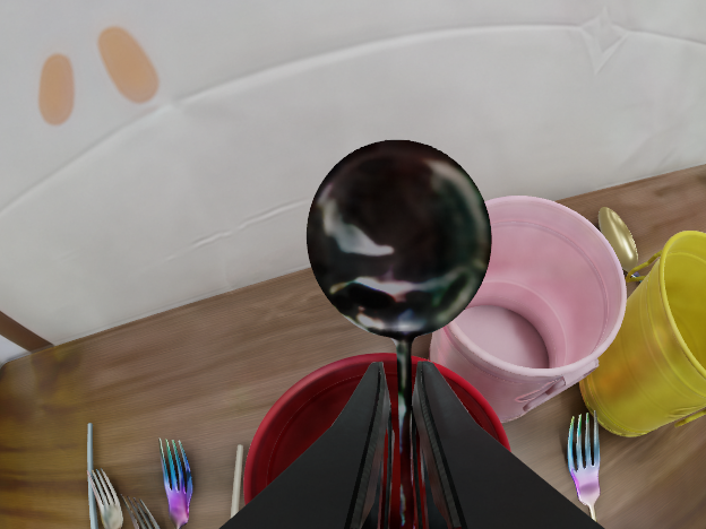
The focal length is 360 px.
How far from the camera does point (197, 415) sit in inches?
9.01

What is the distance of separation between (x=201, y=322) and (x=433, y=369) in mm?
233

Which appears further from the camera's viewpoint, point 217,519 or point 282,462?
point 217,519

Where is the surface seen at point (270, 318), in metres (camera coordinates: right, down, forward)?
(-0.062, 0.040, 0.267)

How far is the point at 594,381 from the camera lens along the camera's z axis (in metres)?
0.186

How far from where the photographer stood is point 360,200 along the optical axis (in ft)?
0.211

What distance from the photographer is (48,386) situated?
0.826 feet

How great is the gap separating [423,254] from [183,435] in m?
0.235

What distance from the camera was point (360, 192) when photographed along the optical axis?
2.47 inches

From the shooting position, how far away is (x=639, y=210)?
0.283 metres

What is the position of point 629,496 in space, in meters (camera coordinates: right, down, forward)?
(0.180, 0.153, 0.154)

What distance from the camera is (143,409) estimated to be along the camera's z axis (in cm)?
23.4

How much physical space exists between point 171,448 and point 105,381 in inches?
3.67

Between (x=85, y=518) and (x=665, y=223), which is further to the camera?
(x=665, y=223)

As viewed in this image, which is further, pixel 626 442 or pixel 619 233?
pixel 619 233

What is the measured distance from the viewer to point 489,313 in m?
0.244

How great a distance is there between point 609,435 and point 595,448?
0.71 inches

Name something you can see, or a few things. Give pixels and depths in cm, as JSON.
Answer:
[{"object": "yellow utensil holder", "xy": [682, 315], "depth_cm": 17.5}, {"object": "pale blue chopstick", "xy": [93, 513], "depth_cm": 18.1}, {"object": "rainbow fork", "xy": [178, 499], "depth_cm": 19.2}, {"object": "long spoon", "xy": [384, 206], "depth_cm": 6.6}]
